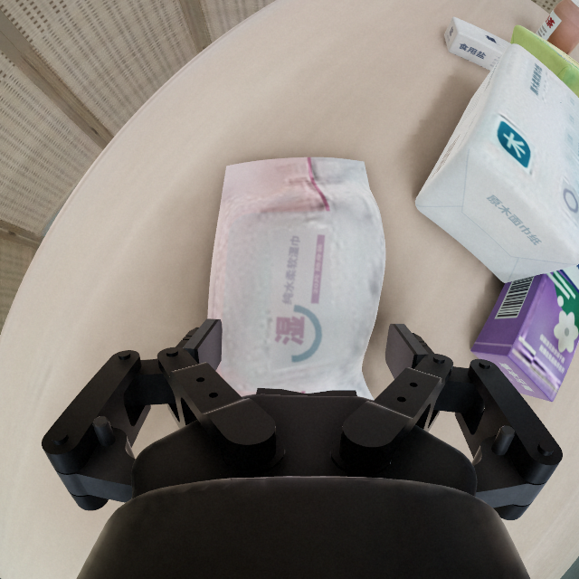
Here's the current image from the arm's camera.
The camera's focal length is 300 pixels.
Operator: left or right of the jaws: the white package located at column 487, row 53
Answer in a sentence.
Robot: Measured against the claw, the white package located at column 487, row 53 lies right.
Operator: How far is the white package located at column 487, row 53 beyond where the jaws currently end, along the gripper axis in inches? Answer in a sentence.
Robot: Ignoring sideways offset, the white package located at column 487, row 53 is ahead of the fingertips along the gripper's axis by 3.9 inches.
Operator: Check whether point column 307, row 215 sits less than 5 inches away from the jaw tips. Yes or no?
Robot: yes
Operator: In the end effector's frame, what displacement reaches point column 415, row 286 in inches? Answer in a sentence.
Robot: Expressed in the hand's own frame, the displacement to point column 415, row 286 is 2.8 inches to the right, 0.8 inches up and 1.2 inches forward.
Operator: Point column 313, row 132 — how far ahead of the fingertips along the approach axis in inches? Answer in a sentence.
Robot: The approach-axis offset between the TCP and point column 313, row 132 is 2.8 inches.
